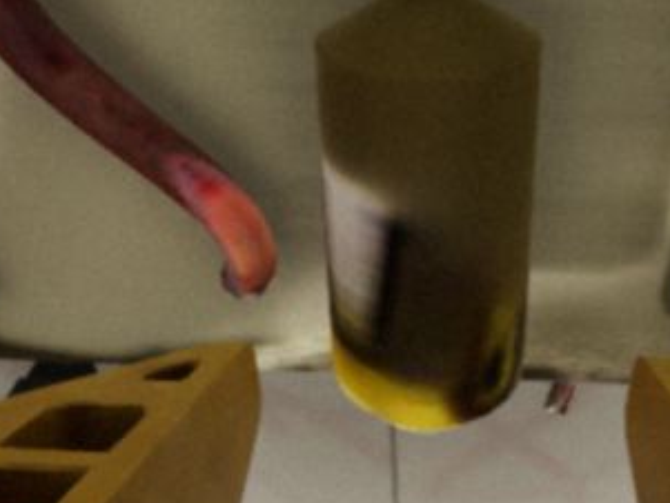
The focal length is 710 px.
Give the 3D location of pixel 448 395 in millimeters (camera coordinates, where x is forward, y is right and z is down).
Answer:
(130, 21, 26)

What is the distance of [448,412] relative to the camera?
0.13 m

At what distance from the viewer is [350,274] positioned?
123mm

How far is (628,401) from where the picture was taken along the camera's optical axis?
3.80 inches

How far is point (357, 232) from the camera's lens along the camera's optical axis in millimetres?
116

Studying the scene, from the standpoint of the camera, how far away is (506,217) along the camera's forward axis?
11.3 centimetres

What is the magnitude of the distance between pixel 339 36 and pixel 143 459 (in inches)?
2.59

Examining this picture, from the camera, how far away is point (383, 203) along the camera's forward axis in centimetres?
11.0

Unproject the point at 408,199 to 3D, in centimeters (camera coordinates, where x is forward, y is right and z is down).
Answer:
(10.8, 1.2, -0.8)

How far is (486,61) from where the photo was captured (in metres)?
0.10

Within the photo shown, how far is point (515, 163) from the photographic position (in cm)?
10.8

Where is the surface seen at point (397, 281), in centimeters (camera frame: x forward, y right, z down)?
(11.7, 1.1, 0.5)

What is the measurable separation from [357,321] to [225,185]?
0.131ft

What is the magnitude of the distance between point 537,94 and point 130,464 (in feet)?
0.25

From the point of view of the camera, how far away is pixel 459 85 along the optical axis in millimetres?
97

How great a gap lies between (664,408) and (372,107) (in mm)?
55
